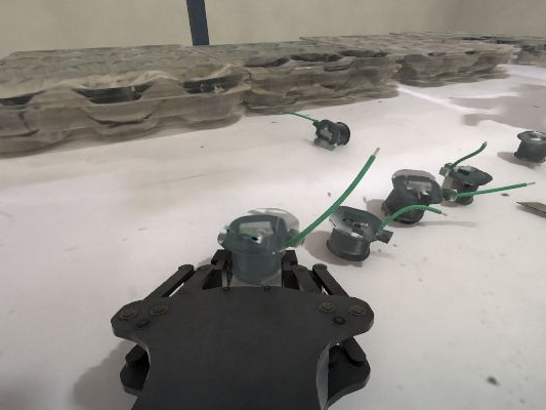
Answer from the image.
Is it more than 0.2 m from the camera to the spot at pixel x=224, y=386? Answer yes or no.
no
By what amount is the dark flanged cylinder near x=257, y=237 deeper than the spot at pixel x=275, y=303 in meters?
0.041
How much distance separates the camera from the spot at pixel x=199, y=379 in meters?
0.066
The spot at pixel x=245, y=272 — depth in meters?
0.149
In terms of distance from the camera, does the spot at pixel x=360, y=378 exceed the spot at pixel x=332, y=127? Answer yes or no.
no
